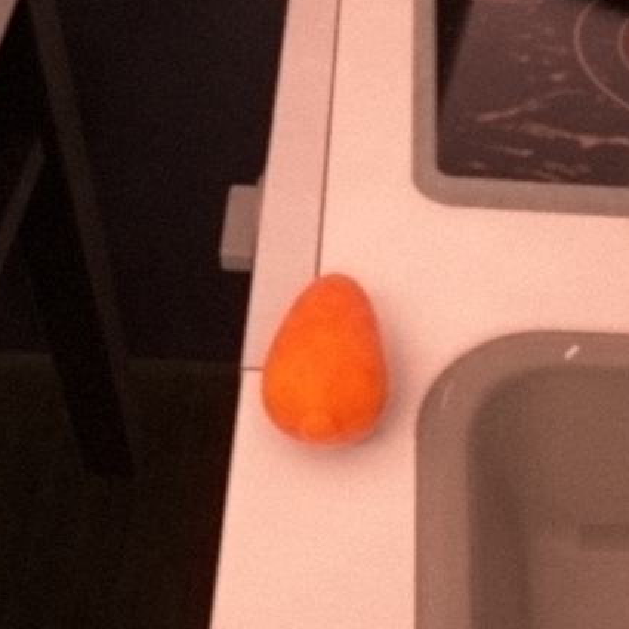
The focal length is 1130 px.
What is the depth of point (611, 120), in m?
0.38
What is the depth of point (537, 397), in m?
0.32
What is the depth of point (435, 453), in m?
0.29
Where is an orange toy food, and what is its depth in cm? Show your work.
Pixel: (338, 329)
Edges: (264, 359), (387, 359)
Size in pixels = 387 − 264 = 123 px
True size ≈ 3.0 cm
Depth = focal length × true size ÷ size in pixels = 1130 × 3.0 ÷ 123 = 27.6 cm
